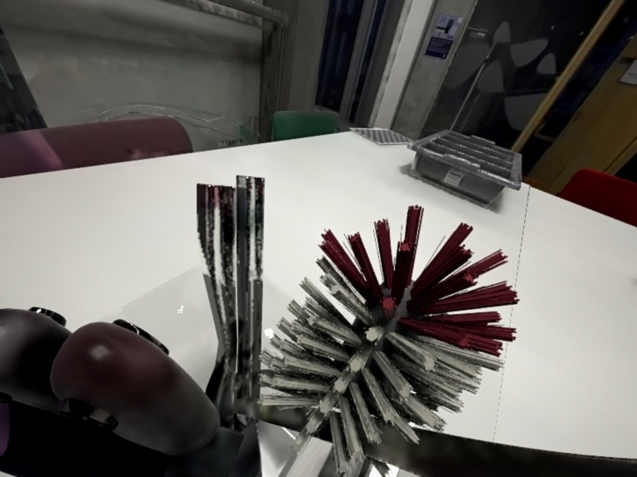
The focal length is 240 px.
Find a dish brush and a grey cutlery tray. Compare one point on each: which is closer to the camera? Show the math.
Dish brush: pixel (367, 380), depth ≈ 7.0 cm
Grey cutlery tray: pixel (458, 152), depth ≈ 78.6 cm
Comparison: 7.0 < 78.6
Answer: dish brush
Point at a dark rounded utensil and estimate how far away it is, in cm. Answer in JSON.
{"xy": [90, 365], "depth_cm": 4.4}
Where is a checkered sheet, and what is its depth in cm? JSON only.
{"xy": [387, 138], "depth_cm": 114.3}
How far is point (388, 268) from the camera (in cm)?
6.8
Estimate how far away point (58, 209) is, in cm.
37.3
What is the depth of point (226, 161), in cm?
62.4
